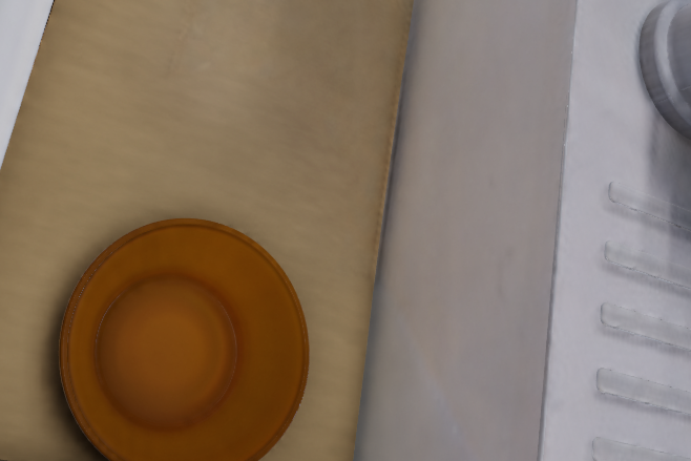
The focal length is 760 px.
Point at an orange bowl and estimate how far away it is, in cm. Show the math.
Pixel: (154, 393)
Endpoints: (58, 352), (309, 352)
Size in the image = 309 - 58 = 251 px
True size ≈ 7.9 cm
Depth = focal length * true size / size in the image = 760 * 7.9 / 251 = 23.9 cm
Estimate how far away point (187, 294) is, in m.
0.257
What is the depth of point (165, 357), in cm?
24.9
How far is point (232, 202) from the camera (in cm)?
27.6
